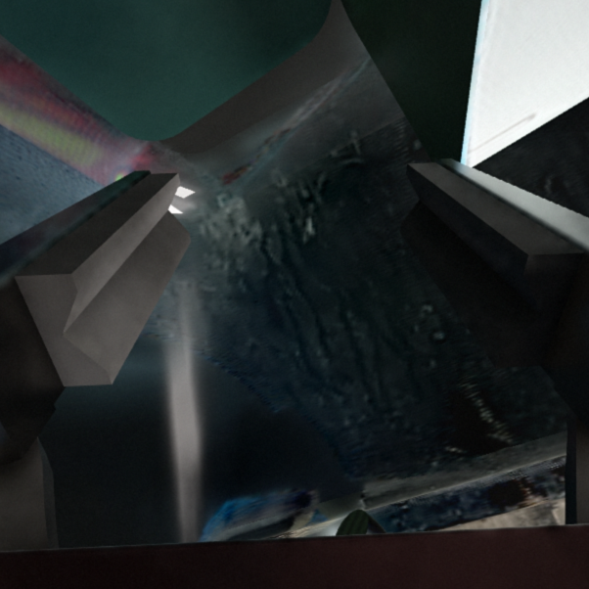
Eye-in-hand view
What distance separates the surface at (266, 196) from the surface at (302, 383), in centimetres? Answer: Approx. 13.2 cm
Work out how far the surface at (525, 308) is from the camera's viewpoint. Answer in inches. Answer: Approx. 2.4 in
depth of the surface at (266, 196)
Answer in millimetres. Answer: Approx. 281 mm
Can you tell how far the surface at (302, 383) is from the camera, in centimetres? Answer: Approx. 25.6 cm
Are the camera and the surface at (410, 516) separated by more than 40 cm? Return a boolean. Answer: False
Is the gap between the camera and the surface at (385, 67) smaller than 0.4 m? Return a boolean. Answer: True
